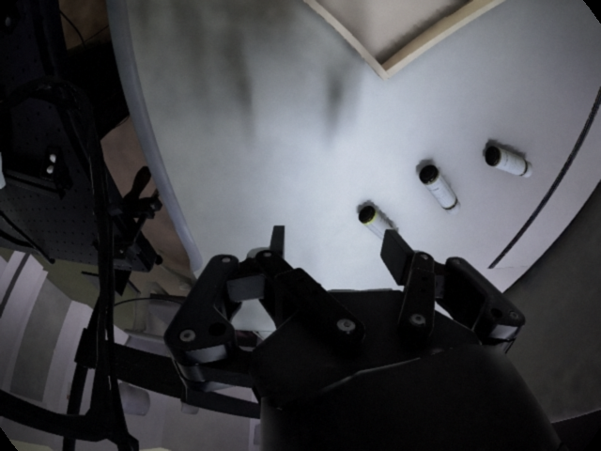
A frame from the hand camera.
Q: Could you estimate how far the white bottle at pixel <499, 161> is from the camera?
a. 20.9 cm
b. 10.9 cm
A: a
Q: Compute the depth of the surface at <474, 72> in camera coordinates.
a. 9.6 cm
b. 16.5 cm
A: b
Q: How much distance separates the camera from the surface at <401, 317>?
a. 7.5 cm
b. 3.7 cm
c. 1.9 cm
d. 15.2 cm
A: a
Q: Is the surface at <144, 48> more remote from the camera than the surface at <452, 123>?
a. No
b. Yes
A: a
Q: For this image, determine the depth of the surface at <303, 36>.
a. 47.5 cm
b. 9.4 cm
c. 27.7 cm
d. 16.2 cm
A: d
